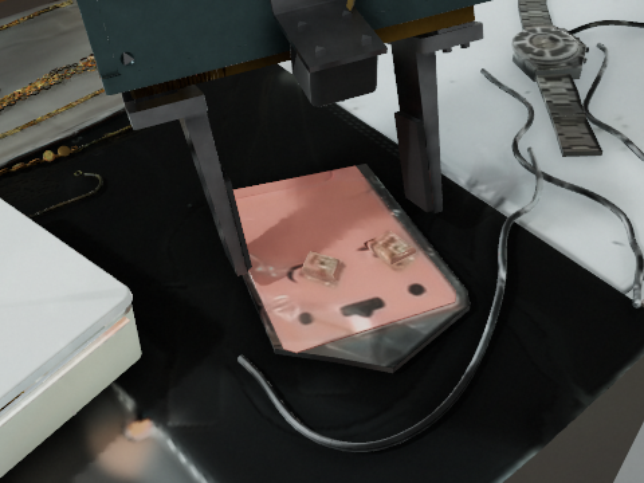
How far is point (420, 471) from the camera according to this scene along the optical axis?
0.24 m

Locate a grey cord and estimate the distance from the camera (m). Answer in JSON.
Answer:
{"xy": [340, 446], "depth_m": 0.245}

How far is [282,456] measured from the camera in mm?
248

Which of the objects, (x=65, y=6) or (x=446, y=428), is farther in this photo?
(x=65, y=6)

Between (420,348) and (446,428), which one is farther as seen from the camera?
(420,348)

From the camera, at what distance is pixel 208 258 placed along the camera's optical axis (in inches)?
12.54

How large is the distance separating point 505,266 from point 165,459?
155 millimetres

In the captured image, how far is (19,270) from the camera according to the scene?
0.27 meters

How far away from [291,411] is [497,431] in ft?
0.24

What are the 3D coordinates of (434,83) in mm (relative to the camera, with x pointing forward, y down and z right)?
(285, -63, 45)

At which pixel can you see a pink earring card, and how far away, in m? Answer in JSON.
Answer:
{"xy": [362, 289], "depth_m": 0.293}

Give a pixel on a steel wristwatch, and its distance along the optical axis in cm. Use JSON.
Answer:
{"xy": [542, 61], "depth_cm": 40.6}

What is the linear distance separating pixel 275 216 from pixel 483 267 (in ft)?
0.32

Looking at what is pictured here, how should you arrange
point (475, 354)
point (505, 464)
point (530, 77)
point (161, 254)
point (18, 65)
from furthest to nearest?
1. point (18, 65)
2. point (530, 77)
3. point (161, 254)
4. point (475, 354)
5. point (505, 464)

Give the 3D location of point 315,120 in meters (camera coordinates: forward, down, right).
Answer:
(0.389, -0.067, -0.003)

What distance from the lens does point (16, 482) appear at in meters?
0.25

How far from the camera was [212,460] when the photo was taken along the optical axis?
0.25 metres

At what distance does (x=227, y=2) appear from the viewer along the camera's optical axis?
239 mm

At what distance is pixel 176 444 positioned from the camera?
253mm

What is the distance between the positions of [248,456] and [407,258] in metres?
0.11
